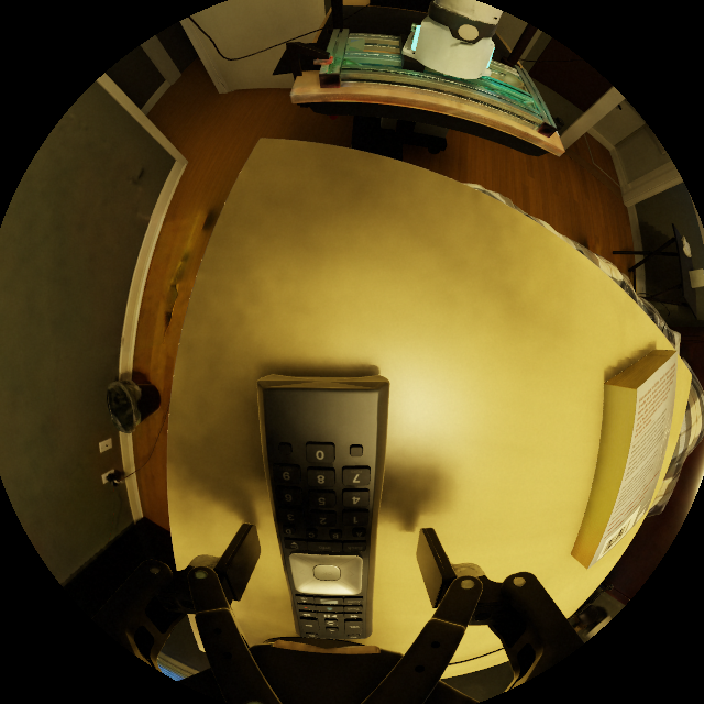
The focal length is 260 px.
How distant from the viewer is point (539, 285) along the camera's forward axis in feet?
0.360

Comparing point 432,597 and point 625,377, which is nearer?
point 432,597

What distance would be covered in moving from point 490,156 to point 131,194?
211.9 cm

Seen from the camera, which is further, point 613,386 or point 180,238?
point 180,238

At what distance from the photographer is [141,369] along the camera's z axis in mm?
1184

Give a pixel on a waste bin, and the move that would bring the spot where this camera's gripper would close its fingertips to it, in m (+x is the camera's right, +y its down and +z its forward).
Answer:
(127, 406), offset (-1.238, 0.208, 0.906)

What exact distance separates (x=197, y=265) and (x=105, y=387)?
2.979ft

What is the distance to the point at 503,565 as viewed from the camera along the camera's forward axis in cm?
11.9

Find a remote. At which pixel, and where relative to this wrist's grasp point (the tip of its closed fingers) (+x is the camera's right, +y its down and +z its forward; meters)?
(330, 583), offset (-0.003, 0.020, -0.021)

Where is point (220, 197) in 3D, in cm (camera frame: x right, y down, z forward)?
(-74.7, -87.8, 114.5)

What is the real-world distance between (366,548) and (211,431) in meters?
0.091

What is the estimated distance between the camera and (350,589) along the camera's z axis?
8.9 cm

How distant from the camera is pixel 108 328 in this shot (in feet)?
3.142

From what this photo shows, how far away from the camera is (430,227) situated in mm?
108

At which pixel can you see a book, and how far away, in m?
(629, 394), 0.091 m

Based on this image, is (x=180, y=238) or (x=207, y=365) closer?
(x=207, y=365)

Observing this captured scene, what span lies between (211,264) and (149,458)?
5.948 ft

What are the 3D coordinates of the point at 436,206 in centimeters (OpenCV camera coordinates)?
(4.1, -7.1, 10.7)

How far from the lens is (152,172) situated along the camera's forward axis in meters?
0.894

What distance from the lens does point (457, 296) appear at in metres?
0.109
